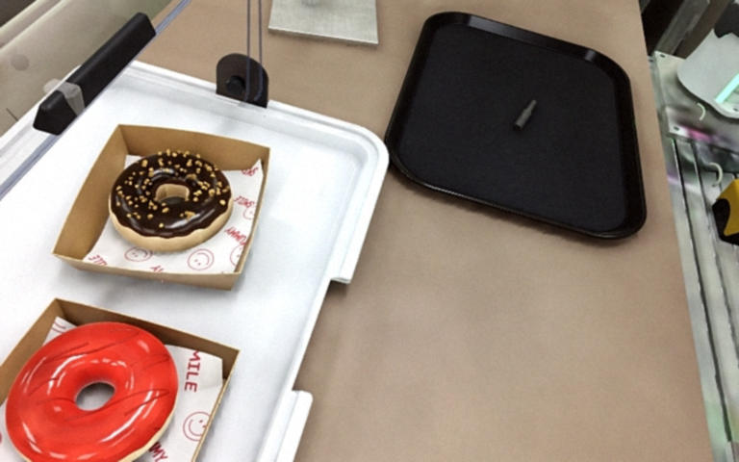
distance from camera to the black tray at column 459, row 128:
627 mm
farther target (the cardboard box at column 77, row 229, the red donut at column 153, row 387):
The cardboard box
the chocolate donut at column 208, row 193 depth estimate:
458 mm
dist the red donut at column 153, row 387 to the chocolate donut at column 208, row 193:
164 mm
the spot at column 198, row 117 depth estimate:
566 mm
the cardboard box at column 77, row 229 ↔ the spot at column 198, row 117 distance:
178 mm
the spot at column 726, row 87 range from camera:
945 mm
